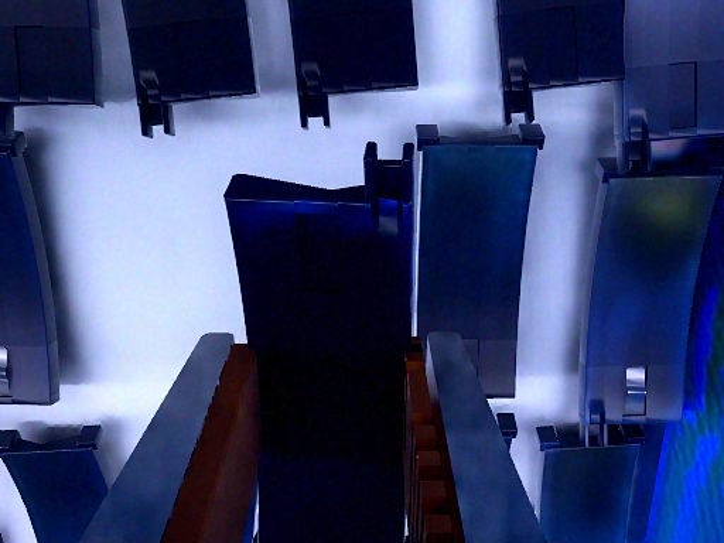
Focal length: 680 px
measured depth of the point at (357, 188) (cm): 7.0
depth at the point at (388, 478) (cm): 8.6
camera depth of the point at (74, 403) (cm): 14.4
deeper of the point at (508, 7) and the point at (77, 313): point at (77, 313)
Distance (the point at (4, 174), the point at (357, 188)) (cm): 7.7
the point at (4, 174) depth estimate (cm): 11.6
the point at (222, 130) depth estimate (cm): 12.1
